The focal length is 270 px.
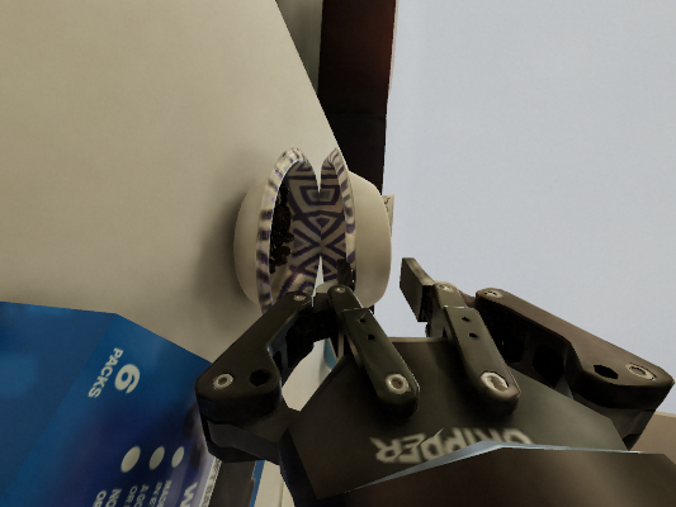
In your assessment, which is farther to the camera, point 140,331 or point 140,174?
point 140,174

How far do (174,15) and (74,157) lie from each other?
0.086 m

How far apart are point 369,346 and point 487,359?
0.033 meters

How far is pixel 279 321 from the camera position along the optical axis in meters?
0.101

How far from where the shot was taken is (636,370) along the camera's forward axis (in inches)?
3.21

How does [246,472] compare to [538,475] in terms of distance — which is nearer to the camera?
[538,475]

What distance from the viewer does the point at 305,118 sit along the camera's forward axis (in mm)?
320

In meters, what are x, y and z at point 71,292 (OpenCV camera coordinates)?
(-0.091, 0.013, 0.088)

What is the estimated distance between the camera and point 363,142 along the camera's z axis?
125.6 cm

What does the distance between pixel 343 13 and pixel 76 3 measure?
1.541 m

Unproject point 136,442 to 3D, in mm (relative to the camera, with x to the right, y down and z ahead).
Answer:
(-56, 53, 73)

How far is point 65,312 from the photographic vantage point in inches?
2.62

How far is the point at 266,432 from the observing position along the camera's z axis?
70mm

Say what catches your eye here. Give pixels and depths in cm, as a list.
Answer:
- patterned bowl (353,217): 15.5 cm

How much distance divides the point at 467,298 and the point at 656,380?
0.195 feet

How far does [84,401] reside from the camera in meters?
0.059

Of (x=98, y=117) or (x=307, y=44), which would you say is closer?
(x=98, y=117)

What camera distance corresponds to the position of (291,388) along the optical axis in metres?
0.349
